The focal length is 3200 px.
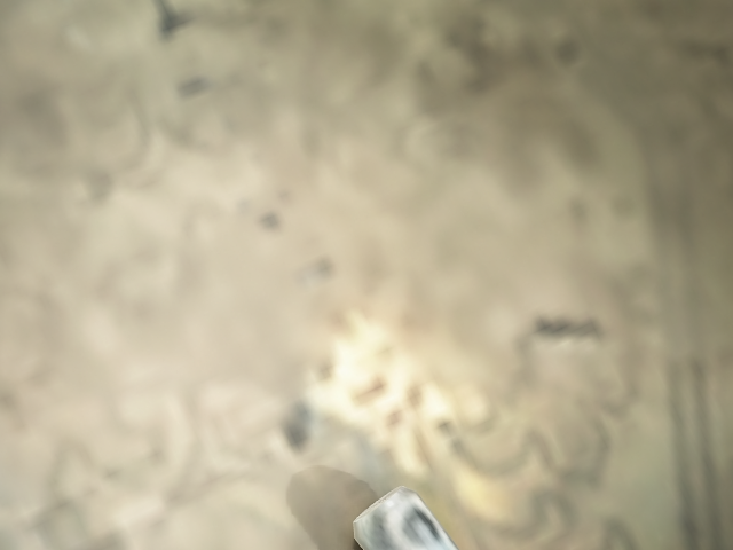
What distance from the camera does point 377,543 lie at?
0.55m

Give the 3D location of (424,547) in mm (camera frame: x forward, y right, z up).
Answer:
(545, 10, -46)

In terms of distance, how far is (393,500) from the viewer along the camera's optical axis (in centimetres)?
54.6

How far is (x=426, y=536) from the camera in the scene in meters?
0.55

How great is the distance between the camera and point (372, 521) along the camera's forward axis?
0.55m

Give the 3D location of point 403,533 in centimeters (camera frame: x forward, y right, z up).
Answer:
(54.4, 0.6, -4.4)

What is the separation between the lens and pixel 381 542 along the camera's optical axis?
1.788ft

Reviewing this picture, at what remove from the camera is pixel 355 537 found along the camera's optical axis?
1.801ft

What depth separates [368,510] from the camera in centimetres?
55.2

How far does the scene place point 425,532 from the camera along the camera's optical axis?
54.6 cm

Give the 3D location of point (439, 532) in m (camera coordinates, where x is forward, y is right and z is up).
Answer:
(0.548, 0.012, -0.044)

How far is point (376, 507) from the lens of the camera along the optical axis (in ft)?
1.80
